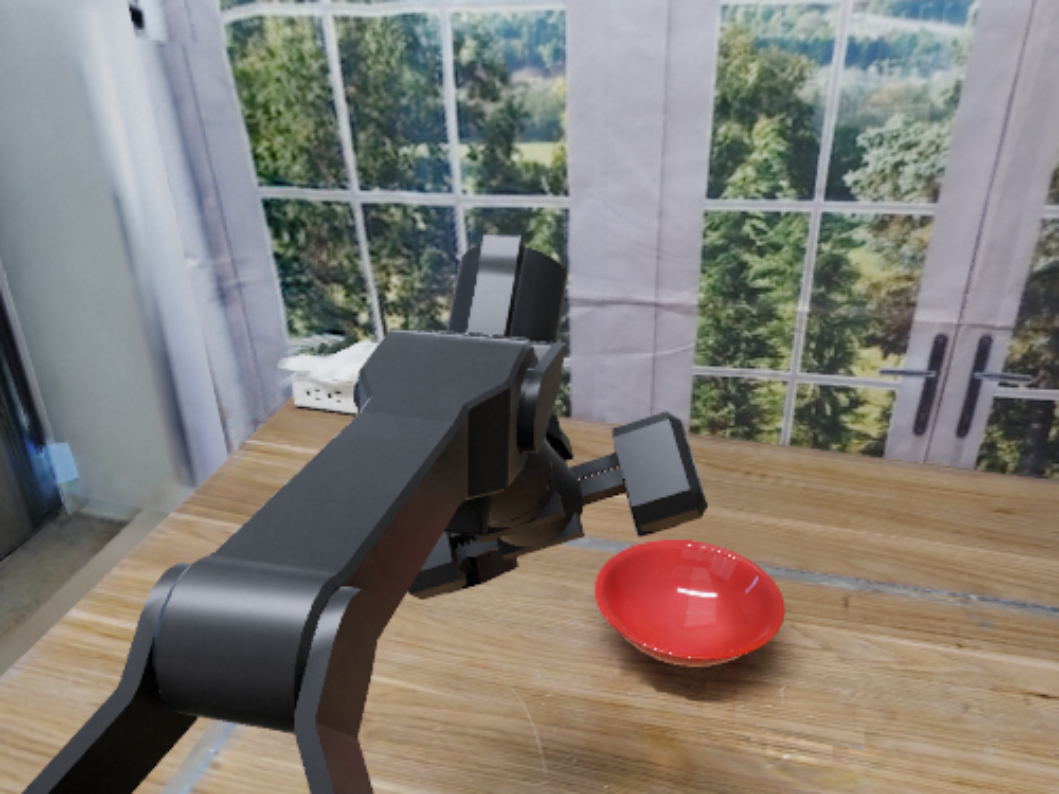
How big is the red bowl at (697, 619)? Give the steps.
Actual size ≈ 16.1 cm
Edge pixels: (597, 603), (783, 603)
Size in pixels = 783 - 597 = 186 px
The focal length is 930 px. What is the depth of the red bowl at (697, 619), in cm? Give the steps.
Depth = focal length · actual size / size in pixels = 930 · 16.1 / 186 = 80.5 cm
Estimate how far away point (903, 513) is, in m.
1.020
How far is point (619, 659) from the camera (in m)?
0.827
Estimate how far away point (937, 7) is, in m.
0.870
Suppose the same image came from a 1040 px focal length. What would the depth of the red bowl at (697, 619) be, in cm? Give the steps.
Depth = focal length · actual size / size in pixels = 1040 · 16.1 / 186 = 90.0 cm
